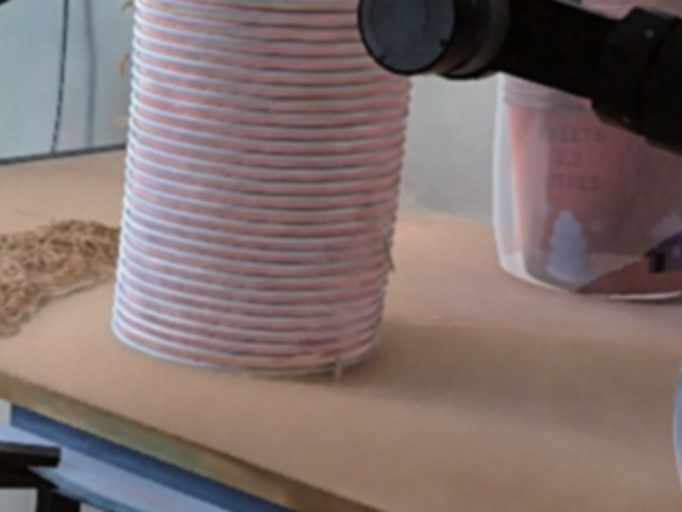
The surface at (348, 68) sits 1142 millimeters from the camera.
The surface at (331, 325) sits 1178 millimeters from the camera.
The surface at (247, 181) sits 1140 millimeters from the camera.
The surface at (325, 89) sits 1134 millimeters from the camera.
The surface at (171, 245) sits 1170 millimeters from the camera.
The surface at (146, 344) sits 1191 millimeters from the camera.
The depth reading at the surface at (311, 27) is 1122 millimeters.
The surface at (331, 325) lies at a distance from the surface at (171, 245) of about 105 millimeters.
